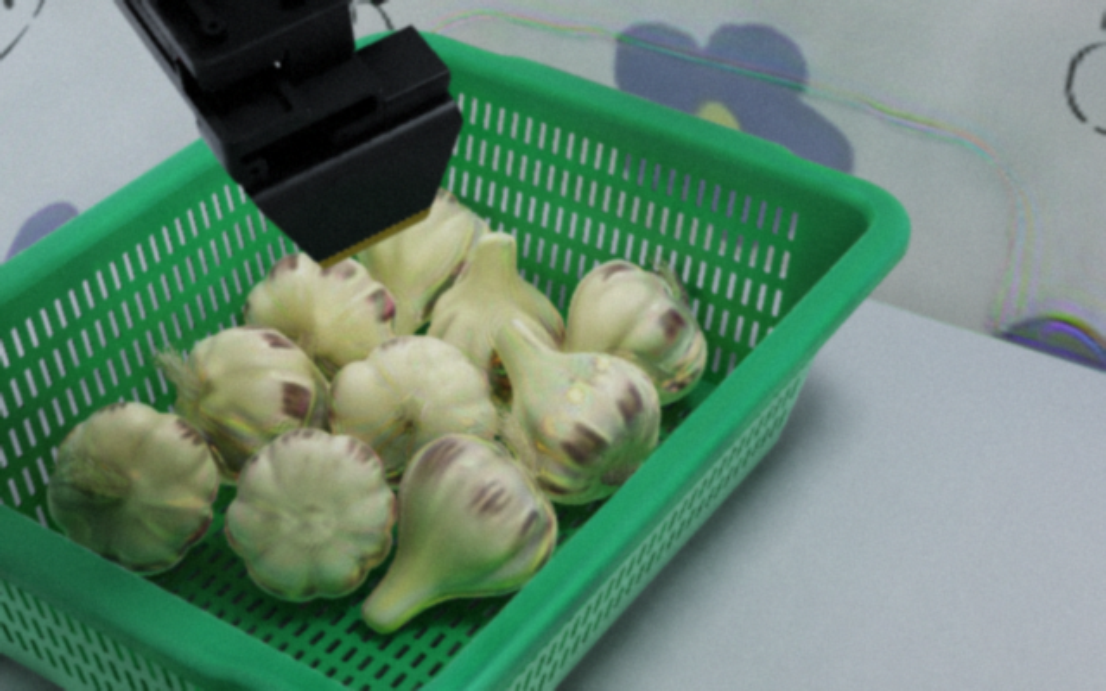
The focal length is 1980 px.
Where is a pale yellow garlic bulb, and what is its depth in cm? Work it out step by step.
Location: (317, 481)
Opposite edges: (293, 601), (329, 433)
Size in pixels = √((329 - 293)² + (601 - 433)²) = 172 px
True size ≈ 6.2 cm
Distance = focal length × true size / size in pixels = 1980 × 6.2 / 172 = 71.4 cm
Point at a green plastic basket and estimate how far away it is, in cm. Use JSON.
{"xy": [78, 589], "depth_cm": 60.0}
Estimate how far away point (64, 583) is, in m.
0.60
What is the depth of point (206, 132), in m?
0.50
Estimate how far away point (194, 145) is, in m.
0.80
